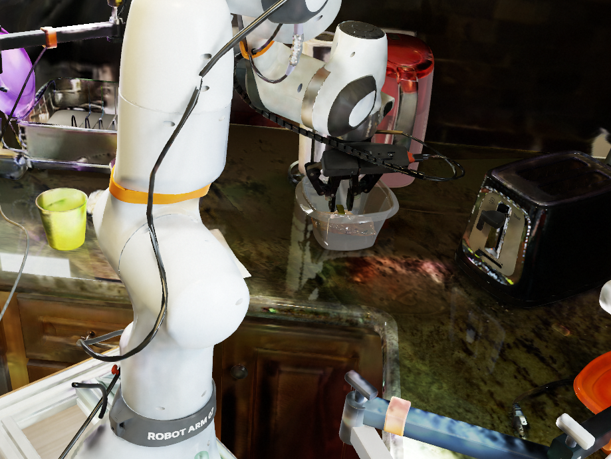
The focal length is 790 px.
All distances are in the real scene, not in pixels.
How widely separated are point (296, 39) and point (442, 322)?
55.5cm

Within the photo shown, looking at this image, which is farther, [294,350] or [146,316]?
[294,350]

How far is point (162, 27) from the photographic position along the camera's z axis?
27.60 inches

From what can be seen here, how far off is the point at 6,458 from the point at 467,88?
1167 mm

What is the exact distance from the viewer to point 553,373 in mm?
1159

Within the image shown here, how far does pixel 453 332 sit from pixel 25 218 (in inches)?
30.39

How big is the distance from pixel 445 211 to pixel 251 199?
373 millimetres

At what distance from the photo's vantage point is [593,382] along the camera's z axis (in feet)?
3.358

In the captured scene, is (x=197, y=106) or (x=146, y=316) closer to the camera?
(x=197, y=106)

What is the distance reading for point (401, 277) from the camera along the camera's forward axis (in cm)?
133.6

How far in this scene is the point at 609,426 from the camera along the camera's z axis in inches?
26.90

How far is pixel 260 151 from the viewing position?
1.691 meters

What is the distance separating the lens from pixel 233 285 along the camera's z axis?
0.788 m

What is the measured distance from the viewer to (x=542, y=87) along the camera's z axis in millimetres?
1697

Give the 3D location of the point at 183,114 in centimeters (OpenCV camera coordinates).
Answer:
(-11.3, -10.7, 73.5)

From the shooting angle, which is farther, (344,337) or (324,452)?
(324,452)

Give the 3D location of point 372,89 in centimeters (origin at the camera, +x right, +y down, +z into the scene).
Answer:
(9.6, -20.1, 114.1)
